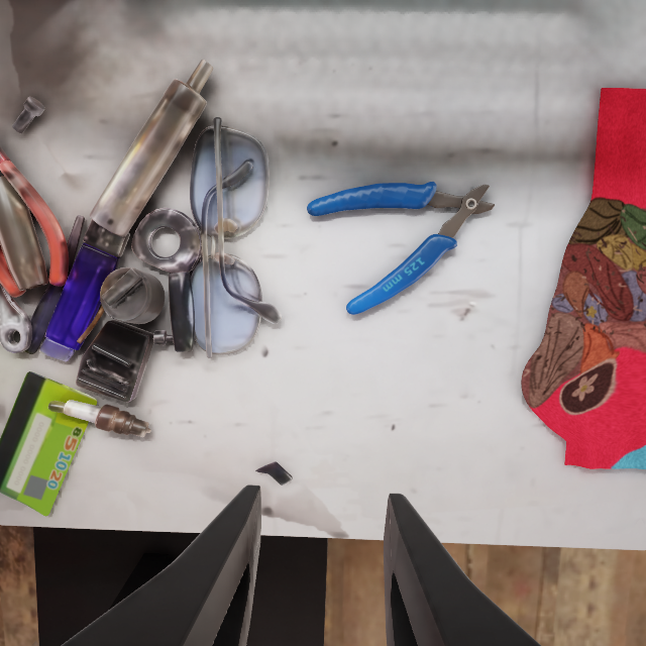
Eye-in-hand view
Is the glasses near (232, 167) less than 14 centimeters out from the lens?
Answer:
Nope.
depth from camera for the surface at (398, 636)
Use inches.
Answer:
3.6 inches.
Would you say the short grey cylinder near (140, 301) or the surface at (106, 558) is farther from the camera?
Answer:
The surface at (106, 558).
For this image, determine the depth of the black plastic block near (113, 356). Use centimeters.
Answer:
34.0 centimeters.
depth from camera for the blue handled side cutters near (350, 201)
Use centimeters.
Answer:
32.6 centimeters.
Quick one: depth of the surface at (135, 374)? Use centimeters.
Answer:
34.5 centimeters.
